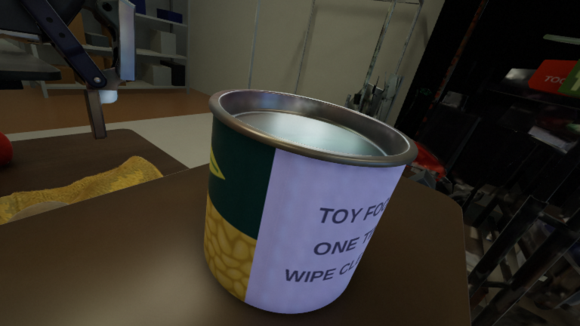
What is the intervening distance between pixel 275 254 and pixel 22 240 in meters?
0.085

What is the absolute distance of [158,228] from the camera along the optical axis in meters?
0.092

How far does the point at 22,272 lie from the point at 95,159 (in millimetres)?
357

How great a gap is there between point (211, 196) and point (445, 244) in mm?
124

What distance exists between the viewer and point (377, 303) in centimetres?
8.3

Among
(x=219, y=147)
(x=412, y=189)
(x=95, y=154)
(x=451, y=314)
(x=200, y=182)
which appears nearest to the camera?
(x=219, y=147)

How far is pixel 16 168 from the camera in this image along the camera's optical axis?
0.968 feet

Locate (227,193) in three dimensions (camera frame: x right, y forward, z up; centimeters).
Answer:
(-1.7, 6.2, -0.8)

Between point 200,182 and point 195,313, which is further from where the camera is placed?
point 200,182

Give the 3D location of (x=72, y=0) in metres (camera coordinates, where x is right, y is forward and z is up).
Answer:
(-0.147, 0.155, 0.109)

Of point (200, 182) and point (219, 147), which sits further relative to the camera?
point (200, 182)

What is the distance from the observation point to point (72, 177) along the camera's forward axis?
30.2 centimetres

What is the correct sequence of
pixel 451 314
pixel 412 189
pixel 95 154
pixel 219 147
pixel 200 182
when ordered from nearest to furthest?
pixel 219 147 < pixel 451 314 < pixel 200 182 < pixel 412 189 < pixel 95 154

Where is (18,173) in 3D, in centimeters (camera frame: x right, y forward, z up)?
(-34.0, 28.9, -1.3)

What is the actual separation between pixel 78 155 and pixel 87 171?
0.054 m

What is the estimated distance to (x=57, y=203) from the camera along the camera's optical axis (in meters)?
0.191

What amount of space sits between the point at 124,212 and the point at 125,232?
1.2 centimetres

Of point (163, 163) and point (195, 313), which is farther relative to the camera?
point (163, 163)

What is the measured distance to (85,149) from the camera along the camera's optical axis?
0.369m

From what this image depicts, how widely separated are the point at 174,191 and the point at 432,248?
0.439 feet

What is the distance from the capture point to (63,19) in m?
0.155

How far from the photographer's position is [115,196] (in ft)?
0.337

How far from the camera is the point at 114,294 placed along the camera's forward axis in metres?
0.067
